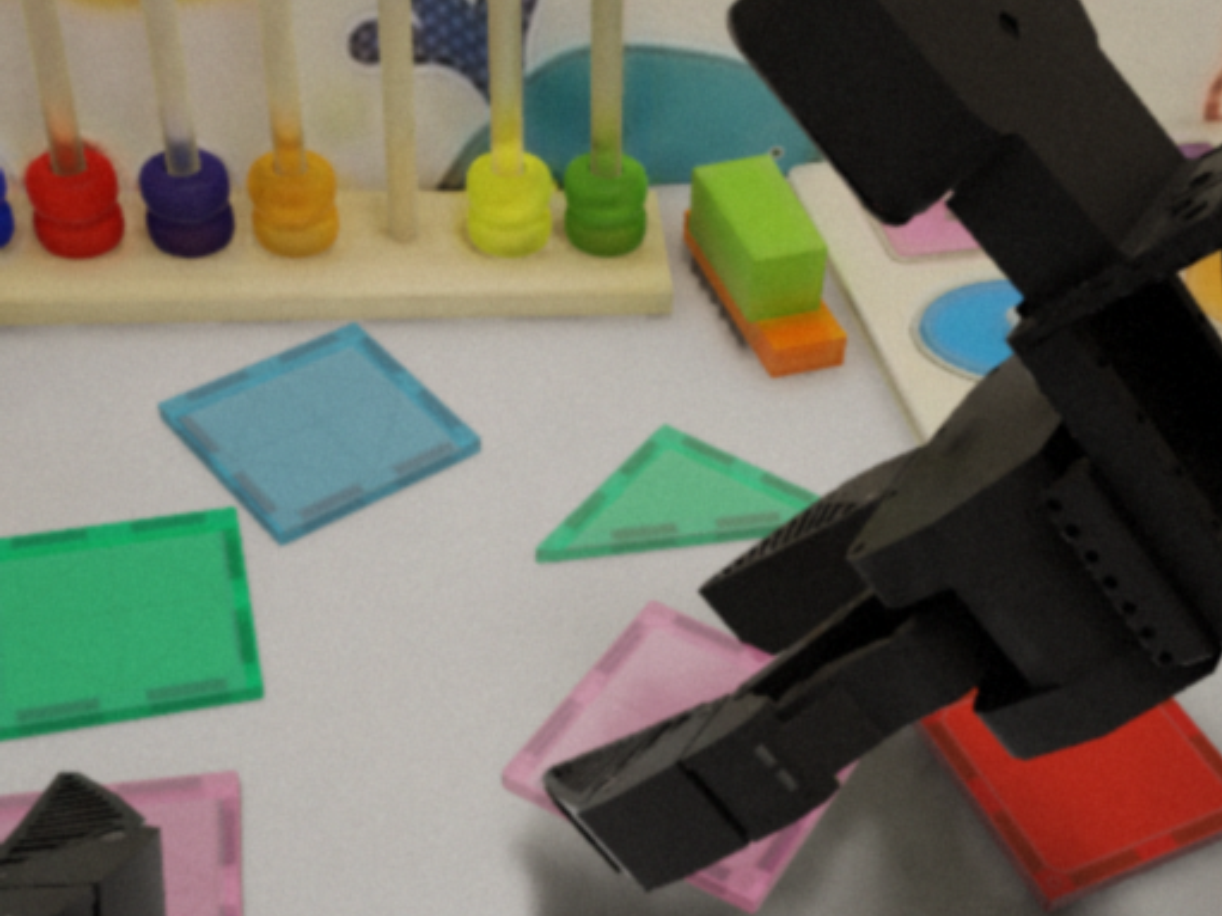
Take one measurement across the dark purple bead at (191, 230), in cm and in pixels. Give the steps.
Real size ≈ 2.9 cm
Edges: (148, 235), (234, 227)
Apparent size = √((234 − 148)² + (235 − 227)²) = 86 px
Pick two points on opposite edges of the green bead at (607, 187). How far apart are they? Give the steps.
Real size ≈ 2.9 cm
Edges: (564, 187), (648, 187)
Apparent size = 648 − 564 = 84 px
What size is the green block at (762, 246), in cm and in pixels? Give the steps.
Real size ≈ 6.5 cm
Edges: (712, 165), (804, 312)
Apparent size = √((804 − 712)² + (312 − 165)²) = 173 px
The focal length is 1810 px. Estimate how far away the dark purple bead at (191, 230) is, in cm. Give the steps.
Depth = focal length × real size / apparent size = 1810 × 2.9 / 86 = 61.0 cm
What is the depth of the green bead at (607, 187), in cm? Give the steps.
Depth = focal length × real size / apparent size = 1810 × 2.9 / 84 = 62.5 cm
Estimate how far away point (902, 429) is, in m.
0.619
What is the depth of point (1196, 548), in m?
0.317
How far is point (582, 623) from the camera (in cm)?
54.5
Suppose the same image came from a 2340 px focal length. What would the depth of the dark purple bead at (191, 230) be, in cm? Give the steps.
Depth = focal length × real size / apparent size = 2340 × 2.9 / 86 = 78.9 cm
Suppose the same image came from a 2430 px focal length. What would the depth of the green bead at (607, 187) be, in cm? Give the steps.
Depth = focal length × real size / apparent size = 2430 × 2.9 / 84 = 83.9 cm
